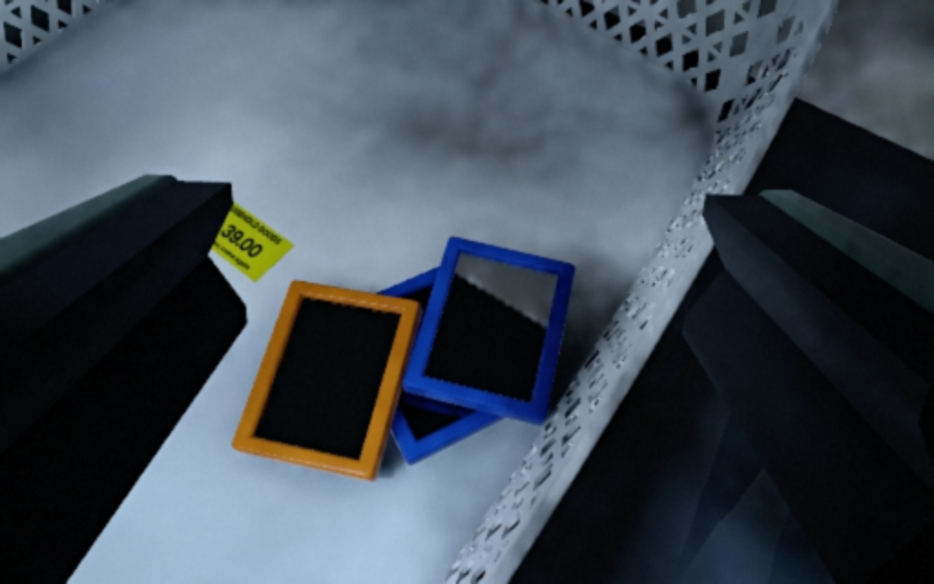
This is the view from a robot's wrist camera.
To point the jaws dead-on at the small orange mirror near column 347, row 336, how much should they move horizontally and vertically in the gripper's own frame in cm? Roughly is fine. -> left by 4, then down by 6
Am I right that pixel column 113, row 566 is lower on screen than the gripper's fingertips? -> yes
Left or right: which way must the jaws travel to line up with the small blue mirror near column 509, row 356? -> right
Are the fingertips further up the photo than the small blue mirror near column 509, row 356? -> yes
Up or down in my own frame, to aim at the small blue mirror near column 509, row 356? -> down
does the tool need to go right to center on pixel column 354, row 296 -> no
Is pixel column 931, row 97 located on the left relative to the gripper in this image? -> no
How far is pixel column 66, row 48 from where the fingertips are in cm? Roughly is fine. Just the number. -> 24
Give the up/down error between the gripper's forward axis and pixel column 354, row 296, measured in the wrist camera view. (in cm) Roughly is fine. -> down by 5
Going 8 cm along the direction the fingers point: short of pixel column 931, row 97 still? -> yes
